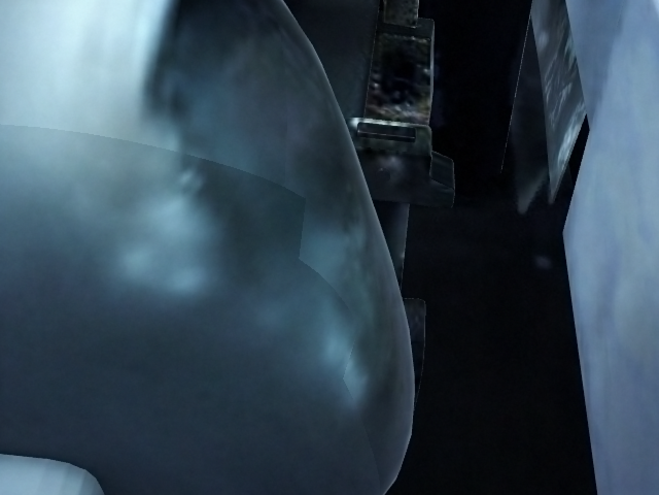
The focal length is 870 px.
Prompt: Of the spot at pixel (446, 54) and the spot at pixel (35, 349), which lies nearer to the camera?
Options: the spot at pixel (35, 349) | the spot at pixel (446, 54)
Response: the spot at pixel (35, 349)

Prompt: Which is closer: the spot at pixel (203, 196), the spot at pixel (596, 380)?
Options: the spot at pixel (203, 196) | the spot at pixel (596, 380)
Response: the spot at pixel (203, 196)

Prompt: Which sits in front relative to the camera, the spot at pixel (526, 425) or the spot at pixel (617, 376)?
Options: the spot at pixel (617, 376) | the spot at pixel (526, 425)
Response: the spot at pixel (617, 376)

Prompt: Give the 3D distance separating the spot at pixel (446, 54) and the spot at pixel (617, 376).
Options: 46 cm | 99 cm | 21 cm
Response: 99 cm

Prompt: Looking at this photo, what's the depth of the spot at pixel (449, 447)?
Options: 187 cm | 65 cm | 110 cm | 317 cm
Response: 110 cm

